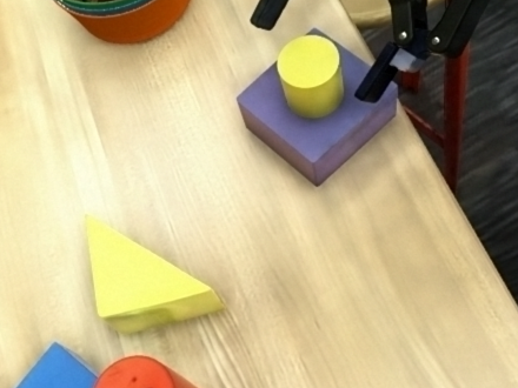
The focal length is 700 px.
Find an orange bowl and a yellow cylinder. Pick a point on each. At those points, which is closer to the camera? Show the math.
Orange bowl: pixel (143, 25), depth: about 53.6 cm
Yellow cylinder: pixel (319, 64), depth: about 42.8 cm
Comparison: 42.8 < 53.6
Answer: yellow cylinder
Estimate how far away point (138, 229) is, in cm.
49.4
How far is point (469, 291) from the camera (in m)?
0.426
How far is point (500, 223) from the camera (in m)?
1.431
